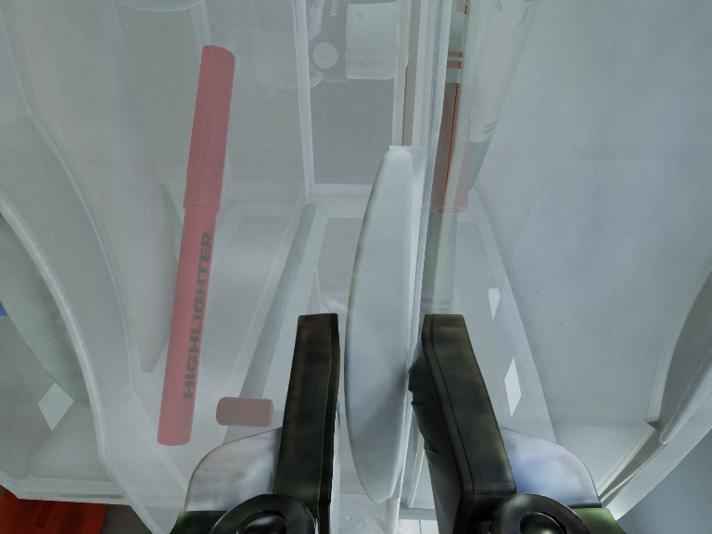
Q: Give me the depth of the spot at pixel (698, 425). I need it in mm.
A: ~136 millimeters
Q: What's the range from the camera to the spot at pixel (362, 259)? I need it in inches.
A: ~2.8 inches
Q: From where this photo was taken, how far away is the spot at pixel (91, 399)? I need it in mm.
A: ~118 millimeters
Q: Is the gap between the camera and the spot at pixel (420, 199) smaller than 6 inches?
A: Yes
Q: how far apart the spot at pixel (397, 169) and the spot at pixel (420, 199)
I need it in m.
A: ~0.014 meters
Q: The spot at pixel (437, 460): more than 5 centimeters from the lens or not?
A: Yes
